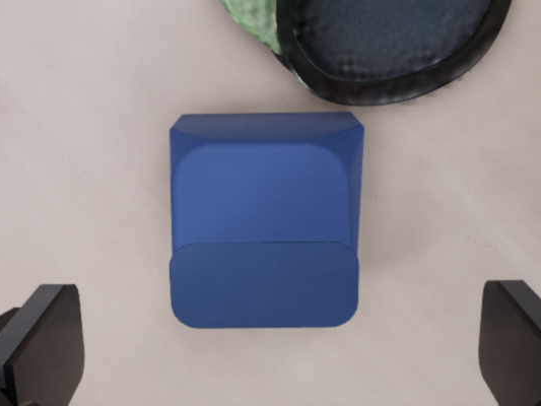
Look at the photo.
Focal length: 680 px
Query: Say the depth of the blue block near 294,176.
(A) 8.3 inches
(B) 4.0 inches
(C) 16.9 inches
(D) 2.0 inches
Result: A
Query: i need the depth for point 59,237
(A) 5.7 inches
(B) 10.5 inches
Result: B
Query: Of the two, point 11,376 and point 22,197, which is closest to the camera?
(A) point 22,197
(B) point 11,376
Result: B
Query: Estimate, in the real 3D scene, the distance from point 22,197 to the blue block near 294,176.
(A) 10.9 inches
(B) 7.1 inches
(C) 4.6 inches
Result: C
Query: Which has the larger distance to the camera, point 31,286 or point 180,134?
(A) point 31,286
(B) point 180,134
Result: A
Query: What's the distance from my viewpoint to point 390,59?
(A) 9.6 inches
(B) 6.5 inches
Result: A
Query: Estimate the distance from the camera to point 307,216.
(A) 4.4 inches
(B) 8.4 inches
Result: B
Query: Please determine how far apart point 31,286 and point 180,134 are.
(A) 4.1 inches
(B) 8.3 inches
Result: A
